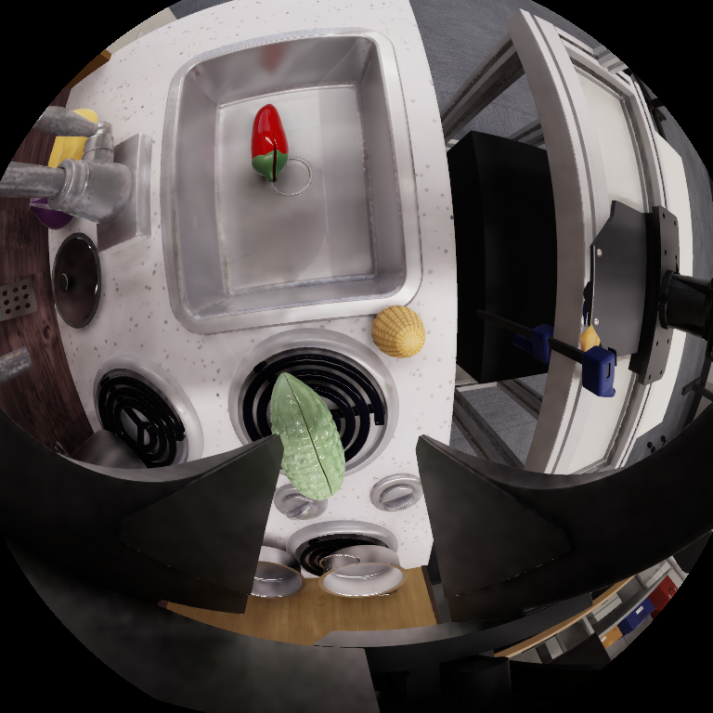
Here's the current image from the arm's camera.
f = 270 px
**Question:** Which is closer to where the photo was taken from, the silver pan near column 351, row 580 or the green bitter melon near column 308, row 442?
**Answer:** green bitter melon

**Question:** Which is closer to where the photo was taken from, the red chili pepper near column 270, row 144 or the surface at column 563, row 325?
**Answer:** red chili pepper near column 270, row 144

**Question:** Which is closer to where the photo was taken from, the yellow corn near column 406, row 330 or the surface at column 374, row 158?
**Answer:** yellow corn near column 406, row 330

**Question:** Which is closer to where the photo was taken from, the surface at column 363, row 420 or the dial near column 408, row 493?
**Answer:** surface at column 363, row 420

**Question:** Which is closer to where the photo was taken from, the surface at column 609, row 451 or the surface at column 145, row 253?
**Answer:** surface at column 145, row 253

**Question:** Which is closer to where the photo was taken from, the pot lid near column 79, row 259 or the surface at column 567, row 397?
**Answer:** pot lid near column 79, row 259

